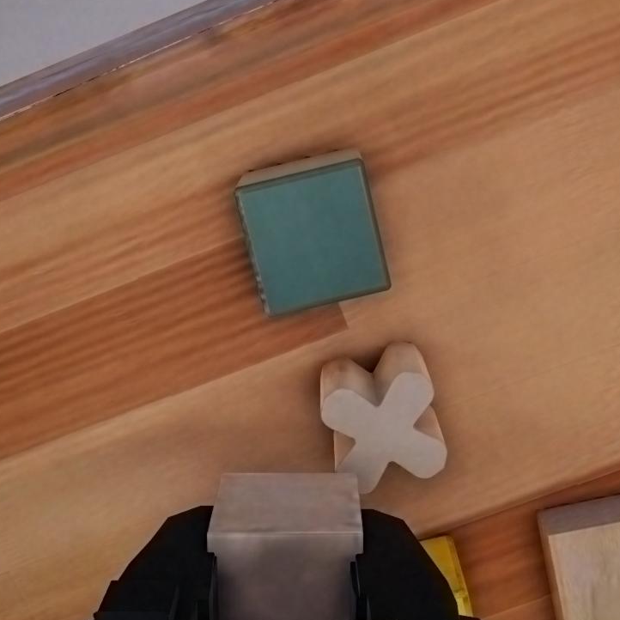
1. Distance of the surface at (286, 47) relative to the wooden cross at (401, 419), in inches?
3.6
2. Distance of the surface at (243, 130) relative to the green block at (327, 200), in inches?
1.5
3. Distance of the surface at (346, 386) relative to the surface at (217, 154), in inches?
2.5
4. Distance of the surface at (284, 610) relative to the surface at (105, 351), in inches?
3.6
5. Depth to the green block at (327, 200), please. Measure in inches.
8.2
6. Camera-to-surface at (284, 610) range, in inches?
7.3
